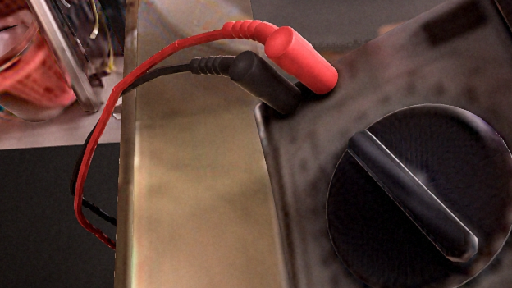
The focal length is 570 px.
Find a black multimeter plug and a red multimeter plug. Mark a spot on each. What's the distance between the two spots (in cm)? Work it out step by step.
Black multimeter plug: pixel (253, 77), depth ≈ 15.9 cm
Red multimeter plug: pixel (281, 48), depth ≈ 15.4 cm
Offset across the image ≈ 1.0 cm
Depth offset = 15.9 - 15.4 = 0.5 cm
Total distance = √(offset across the image² + depth offset²) = √(1.0² + 0.5²) = 1.1 cm
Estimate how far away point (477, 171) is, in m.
0.126
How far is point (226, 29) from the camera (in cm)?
17.5
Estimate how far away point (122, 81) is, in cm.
20.7
